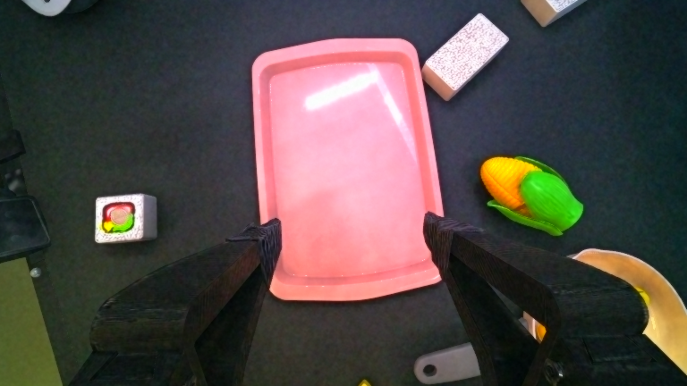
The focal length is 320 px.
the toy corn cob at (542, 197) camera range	9.2 inches.
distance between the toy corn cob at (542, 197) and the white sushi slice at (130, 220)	12.5 inches.
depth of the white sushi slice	10.0 inches.
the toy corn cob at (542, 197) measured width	1.3 inches.
